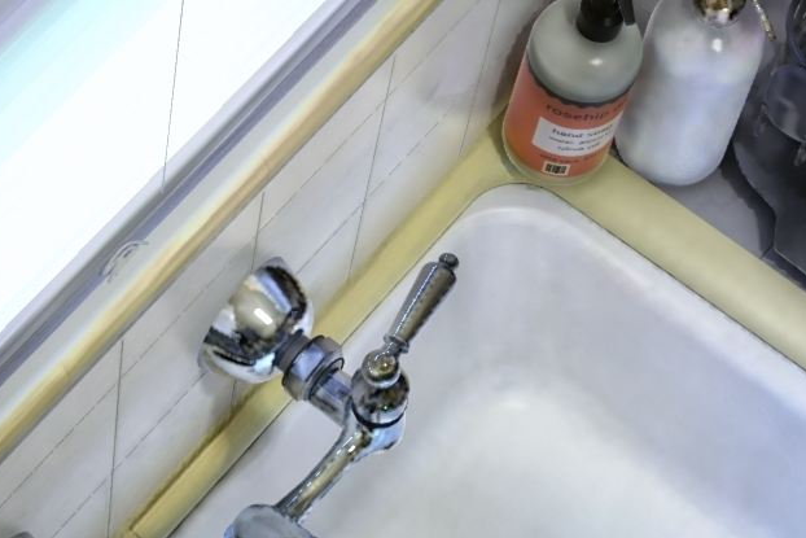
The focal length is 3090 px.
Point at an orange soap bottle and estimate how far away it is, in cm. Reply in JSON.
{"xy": [563, 92], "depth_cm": 176.7}
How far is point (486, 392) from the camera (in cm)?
198.0
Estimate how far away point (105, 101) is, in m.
1.306
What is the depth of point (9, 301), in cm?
136.8
